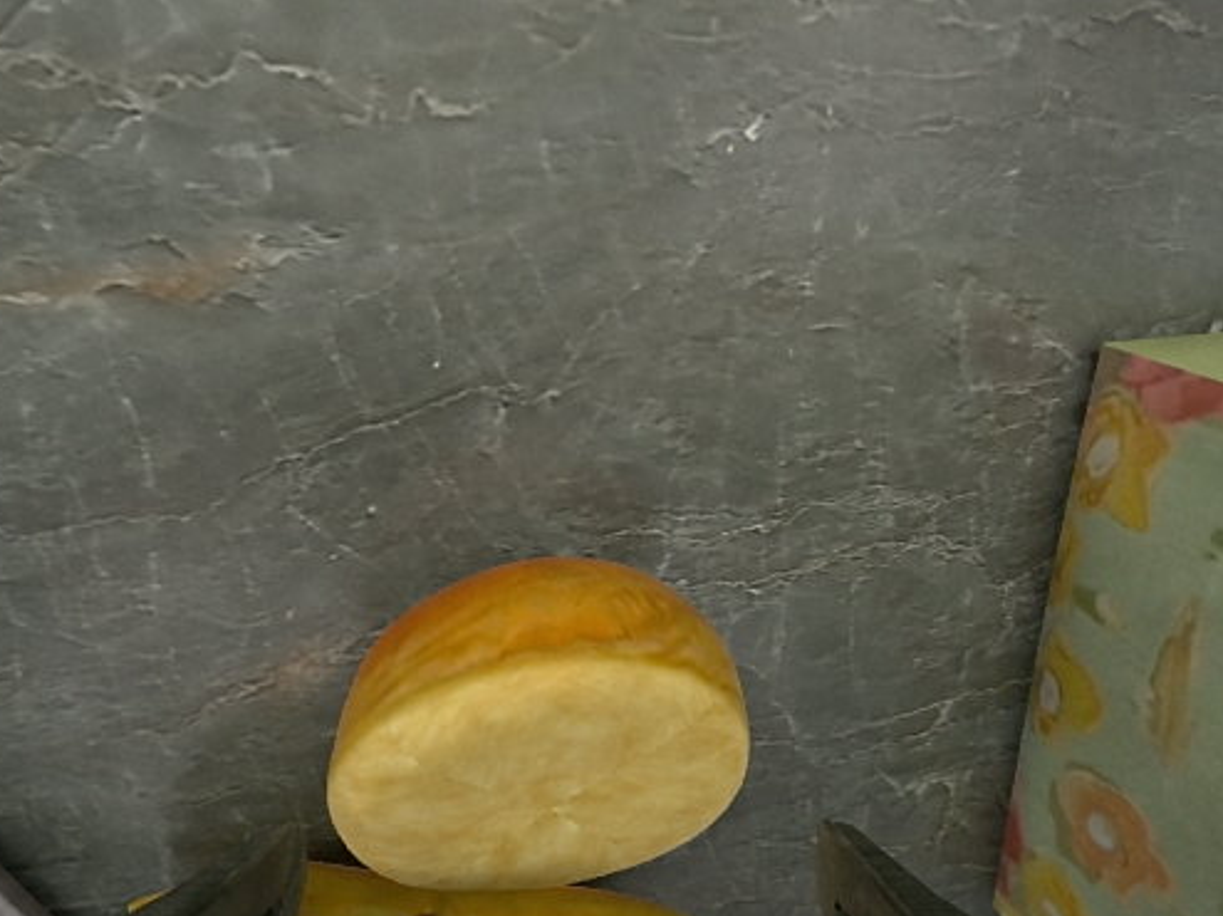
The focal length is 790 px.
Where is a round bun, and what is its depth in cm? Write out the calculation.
Pixel: (511, 756)
Opposite edges: (327, 776), (737, 674)
Size in pixels = sqrt((737 - 327)^2 + (776 - 674)^2) = 422 px
Physical size ≈ 8.7 cm
Distance from the camera = focal length * physical size / size in pixels = 790 * 8.7 / 422 = 16.3 cm
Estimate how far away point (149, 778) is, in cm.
20.1
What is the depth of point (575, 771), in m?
0.165
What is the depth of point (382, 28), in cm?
16.2
